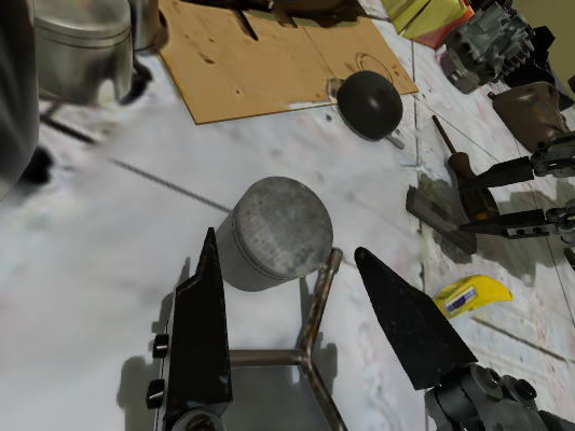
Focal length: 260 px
1. the grey piston at (275, 232) vs the grey engine component at (479, 50), which is further away
Return JSON.
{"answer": "grey engine component"}
2. What's the distance from my viewpoint to the dark grey dome at (361, 107) (millimetres)? Return JSON.
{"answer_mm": 263}
3. Range to the yellow utility knife at (455, 296) (millimetres)? Return JSON.
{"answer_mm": 239}
4. For this image, determine the depth of the brown housing at (543, 115). Use millimetres. Return JSON.
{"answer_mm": 497}
5. Of pixel (379, 131) and pixel (215, 98), which one is farther from the camera? Return JSON.
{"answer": "pixel (379, 131)"}
6. So how far away from us is pixel (14, 142) in this picture (millimetres)? Return JSON.
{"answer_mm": 100}
